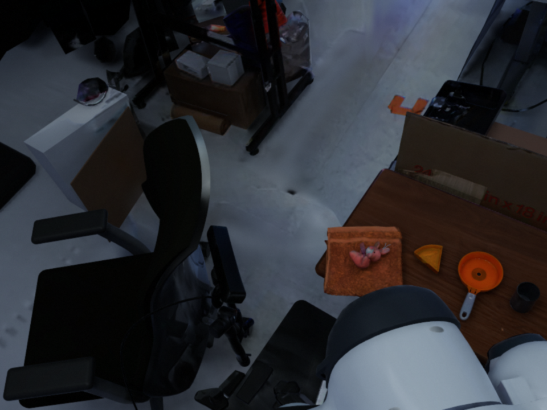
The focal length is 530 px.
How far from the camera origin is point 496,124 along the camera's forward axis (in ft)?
5.205

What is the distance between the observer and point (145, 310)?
104.3 cm

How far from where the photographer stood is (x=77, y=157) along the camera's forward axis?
7.160ft

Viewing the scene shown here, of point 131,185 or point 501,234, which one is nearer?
point 501,234

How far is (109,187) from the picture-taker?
86.18 inches

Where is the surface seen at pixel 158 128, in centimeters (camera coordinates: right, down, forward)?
(-25.9, -17.2, 117.1)

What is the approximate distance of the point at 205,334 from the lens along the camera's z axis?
1415mm

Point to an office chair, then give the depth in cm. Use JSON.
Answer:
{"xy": [108, 300], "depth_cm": 159.0}

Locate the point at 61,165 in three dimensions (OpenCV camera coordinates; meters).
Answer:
(-0.882, -0.162, 2.148)

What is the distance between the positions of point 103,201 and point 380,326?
1.952 m

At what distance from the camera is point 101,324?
1549mm

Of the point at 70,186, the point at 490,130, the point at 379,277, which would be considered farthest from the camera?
the point at 70,186

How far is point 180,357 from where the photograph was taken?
1296 mm

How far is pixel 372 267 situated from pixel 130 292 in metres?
0.775

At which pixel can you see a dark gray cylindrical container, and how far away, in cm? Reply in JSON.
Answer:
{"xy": [519, 298], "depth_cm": 109.9}

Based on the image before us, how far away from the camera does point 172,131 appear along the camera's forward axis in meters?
1.133

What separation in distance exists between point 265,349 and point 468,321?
1.441ft

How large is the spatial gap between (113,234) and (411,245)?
2.863ft

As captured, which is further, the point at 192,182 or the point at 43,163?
the point at 43,163

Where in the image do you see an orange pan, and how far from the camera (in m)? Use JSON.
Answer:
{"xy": [477, 276], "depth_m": 1.190}
